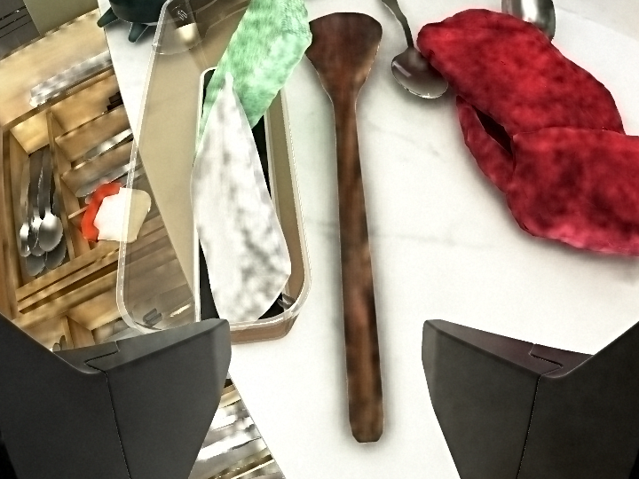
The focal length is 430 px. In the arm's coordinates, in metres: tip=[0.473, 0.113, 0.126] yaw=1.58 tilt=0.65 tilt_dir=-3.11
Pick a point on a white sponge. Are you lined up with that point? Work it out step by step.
White sponge: pixel (223, 200)
Going straight down, the gripper lands at: (332, 395)
Error right in the image ~ -0.044 m
Error up in the image ~ 0.067 m
Image right, in the arm's axes = (cos(yaw), sin(yaw)) = (cos(1.58), sin(1.58)) = (-0.009, 1.000)
Image up, in the arm's axes = (-sin(yaw), cos(yaw)) = (-1.000, -0.009)
Move = error right * image right + error up * image up = -0.044 * (-0.009, 1.000) + 0.067 * (-1.000, -0.009) = (-0.067, -0.045) m
New position = tip + move = (0.473, 0.113) + (-0.067, -0.045) = (0.406, 0.068) m
Distance to move = sqrt((-0.067)**2 + (-0.045)**2) = 0.081 m
Lined up (within 0.02 m)? 0.081 >= 0.02, so no
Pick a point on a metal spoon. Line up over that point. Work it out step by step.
Metal spoon: pixel (422, 76)
Going straight down, the gripper lands at: (332, 395)
Error right in the image ~ 0.064 m
Error up in the image ~ 0.212 m
Image right, in the arm's axes = (cos(yaw), sin(yaw)) = (cos(1.58), sin(1.58)) = (-0.009, 1.000)
Image up, in the arm's axes = (-sin(yaw), cos(yaw)) = (-1.000, -0.009)
Move = error right * image right + error up * image up = 0.064 * (-0.009, 1.000) + 0.212 * (-1.000, -0.009) = (-0.213, 0.062) m
New position = tip + move = (0.473, 0.113) + (-0.213, 0.062) = (0.260, 0.175) m
Distance to move = sqrt((-0.213)**2 + 0.062**2) = 0.222 m
Lined up before moving (within 0.02 m)? 0.222 >= 0.02, so no
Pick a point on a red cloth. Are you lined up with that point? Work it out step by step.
Red cloth: pixel (529, 125)
Going straight down, the gripper lands at: (332, 395)
Error right in the image ~ 0.114 m
Error up in the image ~ 0.136 m
Image right, in the arm's axes = (cos(yaw), sin(yaw)) = (cos(1.58), sin(1.58)) = (-0.009, 1.000)
Image up, in the arm's axes = (-sin(yaw), cos(yaw)) = (-1.000, -0.009)
Move = error right * image right + error up * image up = 0.114 * (-0.009, 1.000) + 0.136 * (-1.000, -0.009) = (-0.137, 0.113) m
New position = tip + move = (0.473, 0.113) + (-0.137, 0.113) = (0.336, 0.226) m
Distance to move = sqrt((-0.137)**2 + 0.113**2) = 0.178 m
Lined up (within 0.02 m)? 0.178 >= 0.02, so no
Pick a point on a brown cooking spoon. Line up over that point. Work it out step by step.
Brown cooking spoon: pixel (359, 35)
Going straight down, the gripper lands at: (332, 395)
Error right in the image ~ 0.019 m
Error up in the image ~ 0.250 m
Image right, in the arm's axes = (cos(yaw), sin(yaw)) = (cos(1.58), sin(1.58)) = (-0.009, 1.000)
Image up, in the arm's axes = (-sin(yaw), cos(yaw)) = (-1.000, -0.009)
Move = error right * image right + error up * image up = 0.019 * (-0.009, 1.000) + 0.250 * (-1.000, -0.009) = (-0.250, 0.017) m
New position = tip + move = (0.473, 0.113) + (-0.250, 0.017) = (0.223, 0.130) m
Distance to move = sqrt((-0.250)**2 + 0.017**2) = 0.251 m
Lined up before moving (within 0.02 m)? 0.251 >= 0.02, so no
